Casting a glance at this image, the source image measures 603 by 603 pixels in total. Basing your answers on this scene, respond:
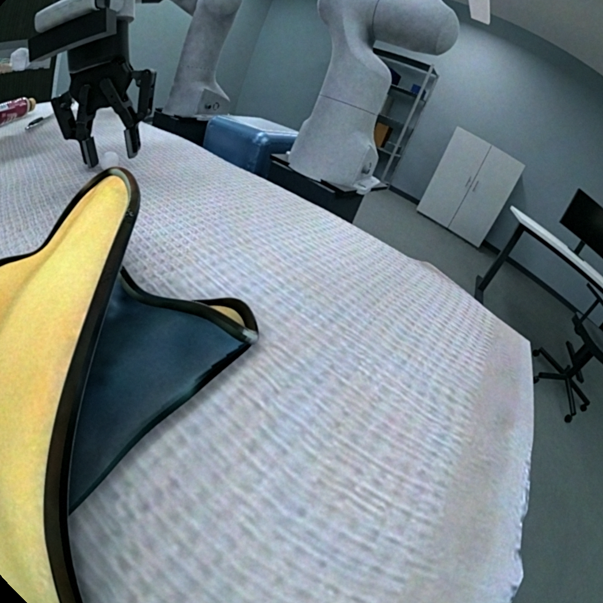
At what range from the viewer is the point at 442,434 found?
15.3cm

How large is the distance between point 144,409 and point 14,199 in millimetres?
292

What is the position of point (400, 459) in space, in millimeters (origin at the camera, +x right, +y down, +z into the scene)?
(51, 85, 137)

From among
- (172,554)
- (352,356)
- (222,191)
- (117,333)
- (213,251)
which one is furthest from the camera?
(222,191)

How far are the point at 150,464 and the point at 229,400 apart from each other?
0.052 meters

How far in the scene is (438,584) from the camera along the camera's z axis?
3.20 inches

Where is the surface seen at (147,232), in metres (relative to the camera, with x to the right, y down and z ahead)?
(-0.132, -0.057, 0.225)

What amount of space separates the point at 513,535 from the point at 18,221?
43.4cm

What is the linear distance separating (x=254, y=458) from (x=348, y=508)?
4.9 cm

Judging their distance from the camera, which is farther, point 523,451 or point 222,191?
point 222,191

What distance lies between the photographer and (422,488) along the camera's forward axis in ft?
0.407

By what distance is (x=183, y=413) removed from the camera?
0.420 ft

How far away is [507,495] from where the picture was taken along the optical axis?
0.398ft

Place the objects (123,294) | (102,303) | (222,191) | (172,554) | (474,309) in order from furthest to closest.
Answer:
(222,191), (474,309), (123,294), (102,303), (172,554)

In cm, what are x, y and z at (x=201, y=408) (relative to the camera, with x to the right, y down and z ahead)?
(-4.9, 5.2, 13.3)

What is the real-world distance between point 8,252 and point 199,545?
0.241 m

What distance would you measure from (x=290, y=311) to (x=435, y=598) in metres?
0.193

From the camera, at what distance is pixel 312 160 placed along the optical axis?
0.458 metres

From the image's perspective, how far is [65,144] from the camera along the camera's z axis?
0.330 metres

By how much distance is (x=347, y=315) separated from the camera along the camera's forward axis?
21.9 cm

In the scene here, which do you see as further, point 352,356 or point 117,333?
point 352,356

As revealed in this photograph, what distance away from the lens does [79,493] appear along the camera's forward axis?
0.076m

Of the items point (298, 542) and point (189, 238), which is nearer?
point (298, 542)
